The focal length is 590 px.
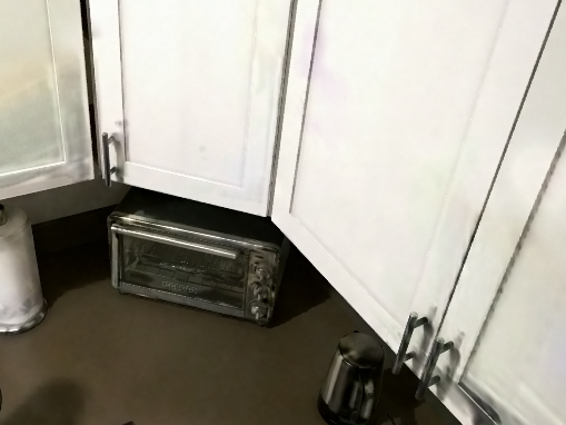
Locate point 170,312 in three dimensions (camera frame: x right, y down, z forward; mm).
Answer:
(-301, 266, 1601)

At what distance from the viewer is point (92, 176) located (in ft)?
4.22

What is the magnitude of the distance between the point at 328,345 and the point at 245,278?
289mm

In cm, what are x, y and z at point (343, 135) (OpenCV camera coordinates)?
(9.9, -12.7, 97.3)

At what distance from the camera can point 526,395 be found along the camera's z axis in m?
0.79

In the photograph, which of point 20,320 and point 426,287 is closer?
point 426,287

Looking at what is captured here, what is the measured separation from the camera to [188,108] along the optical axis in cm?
115.2

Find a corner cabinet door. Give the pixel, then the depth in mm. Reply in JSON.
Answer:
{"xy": [178, 129], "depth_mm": 1186}

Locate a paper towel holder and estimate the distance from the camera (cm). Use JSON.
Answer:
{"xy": [32, 323], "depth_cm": 150.2}

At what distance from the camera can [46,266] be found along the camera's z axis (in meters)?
1.69

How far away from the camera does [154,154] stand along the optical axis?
1.23m

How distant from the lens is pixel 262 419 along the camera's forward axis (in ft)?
4.50

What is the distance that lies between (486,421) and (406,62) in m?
0.51

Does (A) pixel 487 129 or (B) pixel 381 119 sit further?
(B) pixel 381 119

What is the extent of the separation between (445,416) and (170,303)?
0.75 m

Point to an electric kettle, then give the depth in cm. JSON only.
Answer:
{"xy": [325, 413], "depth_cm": 137.7}

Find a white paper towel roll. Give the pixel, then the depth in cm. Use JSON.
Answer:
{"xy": [8, 272], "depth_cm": 137.7}

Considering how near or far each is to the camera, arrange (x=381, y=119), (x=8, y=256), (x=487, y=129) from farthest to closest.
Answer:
(x=8, y=256)
(x=381, y=119)
(x=487, y=129)

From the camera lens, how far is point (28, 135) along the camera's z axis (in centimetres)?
116.1

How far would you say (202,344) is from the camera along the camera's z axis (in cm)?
152.6

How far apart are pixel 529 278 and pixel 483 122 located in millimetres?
198
